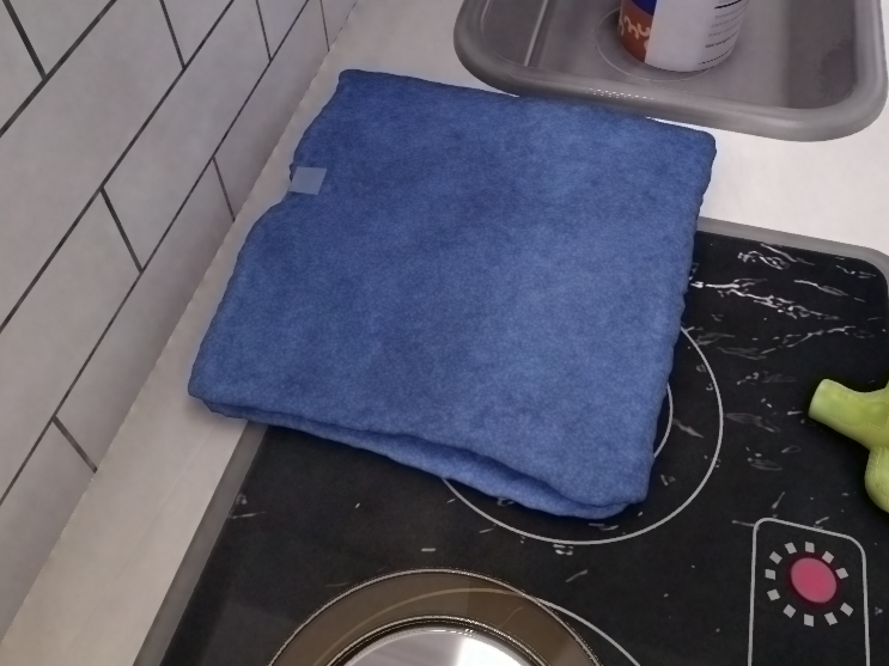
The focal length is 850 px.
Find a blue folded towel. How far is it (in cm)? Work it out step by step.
Position in the image: (513, 270)
Endpoints: (250, 230), (679, 335)
Size in pixels = √((679 - 250)² + (335 - 230)²) = 442 px
Real size ≈ 14.2 cm
Distance = focal length × real size / size in pixels = 850 × 14.2 / 442 = 27.3 cm
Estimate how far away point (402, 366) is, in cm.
25.2
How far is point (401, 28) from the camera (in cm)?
37.8
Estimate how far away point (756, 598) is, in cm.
21.9
